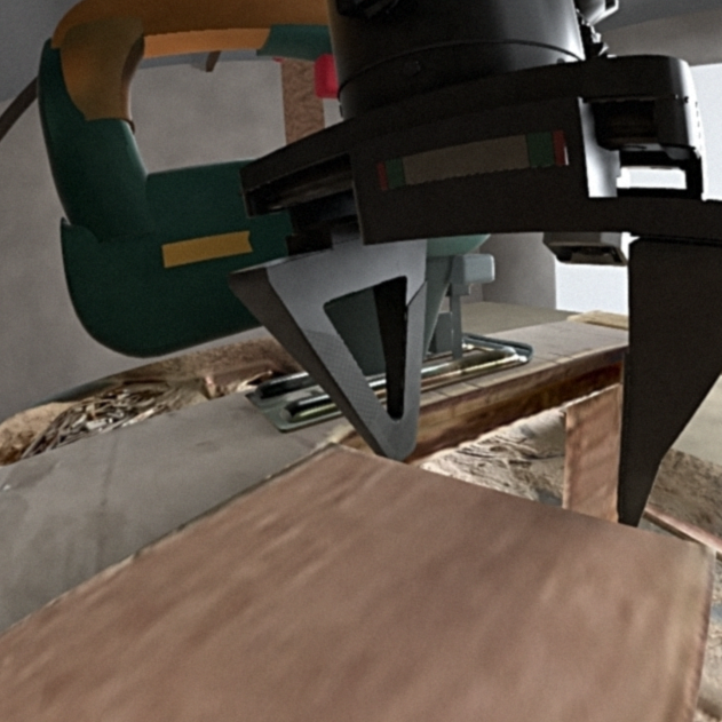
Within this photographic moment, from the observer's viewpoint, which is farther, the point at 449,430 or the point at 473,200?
the point at 449,430

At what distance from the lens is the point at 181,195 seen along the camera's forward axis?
14.7 centimetres

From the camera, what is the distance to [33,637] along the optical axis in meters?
0.060

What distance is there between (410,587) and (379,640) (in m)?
0.013

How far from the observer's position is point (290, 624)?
6.3 centimetres

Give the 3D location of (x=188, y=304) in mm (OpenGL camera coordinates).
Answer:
(-64, 22, -155)

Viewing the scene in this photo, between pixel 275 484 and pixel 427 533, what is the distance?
47 mm

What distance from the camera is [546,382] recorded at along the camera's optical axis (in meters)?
0.220

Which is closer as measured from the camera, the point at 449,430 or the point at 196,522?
the point at 196,522

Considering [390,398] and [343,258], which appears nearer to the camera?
[343,258]

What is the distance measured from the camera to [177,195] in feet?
0.481

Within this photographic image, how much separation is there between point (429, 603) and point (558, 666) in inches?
0.95

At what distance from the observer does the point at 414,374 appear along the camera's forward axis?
0.149m

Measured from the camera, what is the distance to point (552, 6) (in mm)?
62

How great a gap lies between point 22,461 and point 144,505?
126mm

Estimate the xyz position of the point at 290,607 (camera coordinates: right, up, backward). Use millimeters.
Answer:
(-14, -42, -67)

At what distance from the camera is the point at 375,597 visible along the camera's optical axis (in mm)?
67
